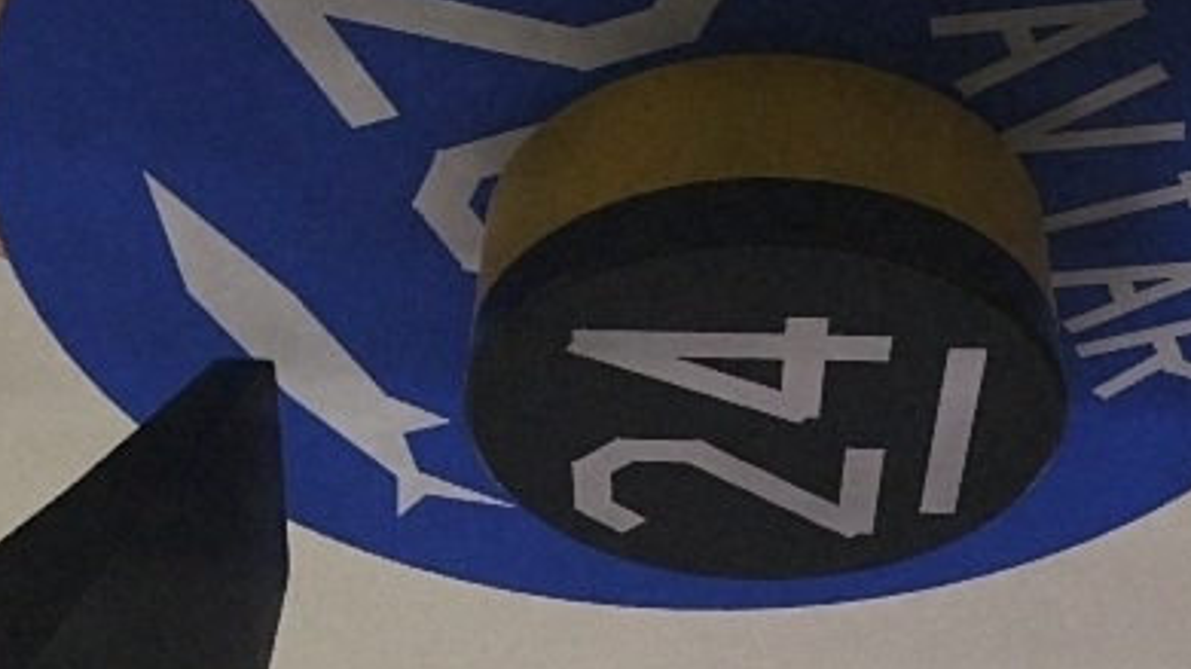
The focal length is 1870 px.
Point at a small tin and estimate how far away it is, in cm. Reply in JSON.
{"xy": [731, 239], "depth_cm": 13.8}
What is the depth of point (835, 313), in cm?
14.3
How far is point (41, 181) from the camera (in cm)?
16.4
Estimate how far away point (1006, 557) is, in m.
0.21
